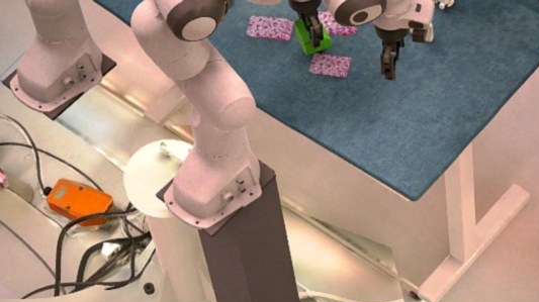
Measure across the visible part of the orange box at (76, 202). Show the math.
Real size ~ 10.3 cm
Opposite edges: (69, 219), (85, 183)
Size in the image = sqrt((85 - 69)**2 + (219 - 183)**2) = 39 px
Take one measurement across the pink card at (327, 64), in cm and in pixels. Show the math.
Real size ~ 8.6 cm
Opposite edges: (311, 62), (348, 67)
Size in the image = sqrt((348 - 311)**2 + (67 - 62)**2) = 37 px
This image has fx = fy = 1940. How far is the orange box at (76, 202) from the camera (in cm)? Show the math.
Depth = focal length * real size / size in the image = 1940 * 10.3 / 39 = 512.4 cm
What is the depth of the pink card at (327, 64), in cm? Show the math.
Depth = focal length * real size / size in the image = 1940 * 8.6 / 37 = 450.9 cm
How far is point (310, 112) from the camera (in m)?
4.301
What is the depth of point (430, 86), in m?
4.313
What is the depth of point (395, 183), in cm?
417.3
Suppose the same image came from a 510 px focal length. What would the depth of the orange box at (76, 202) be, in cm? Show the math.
Depth = focal length * real size / size in the image = 510 * 10.3 / 39 = 134.7 cm
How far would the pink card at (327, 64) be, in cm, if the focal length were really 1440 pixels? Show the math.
Depth = focal length * real size / size in the image = 1440 * 8.6 / 37 = 334.7 cm
